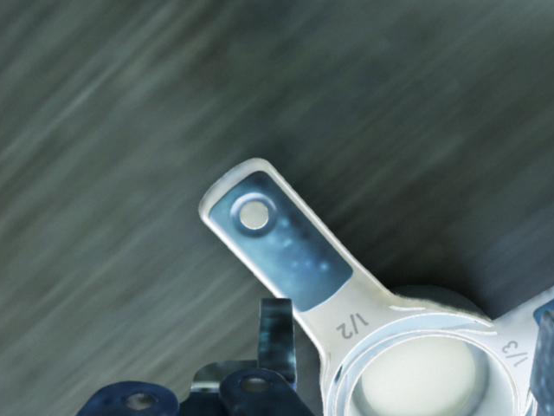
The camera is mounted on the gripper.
Where is pixel (8,366) vertically relative to where my hand is pointing, in the wrist camera image? Answer in inches.
=> Down by 2.2 inches.
From the wrist camera, does pixel (8,366) show up left or right of the gripper?
=> Left.
How far sideways must you move the gripper to be aligned with pixel (480,393)? Answer in inches.
=> Right by 1.7 inches.
How far ahead along the tool axis is pixel (8,366) from the TCP? Answer in inches.
=> 3.4 inches.
How far must the jaws travel forward to reach the level of pixel (480,393)? Answer in inches.
=> 3.1 inches.
wrist camera vertical offset from the gripper's centerline to pixel (480,393)
Answer in inches.
=> Down by 2.5 inches.
